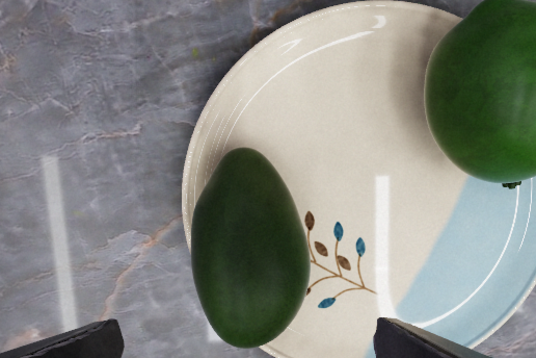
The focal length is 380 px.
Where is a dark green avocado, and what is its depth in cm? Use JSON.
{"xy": [252, 310], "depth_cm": 16.2}
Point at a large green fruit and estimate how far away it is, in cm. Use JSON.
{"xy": [504, 67], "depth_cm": 14.7}
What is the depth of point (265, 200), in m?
0.173
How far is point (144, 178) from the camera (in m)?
0.223
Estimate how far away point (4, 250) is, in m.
0.230
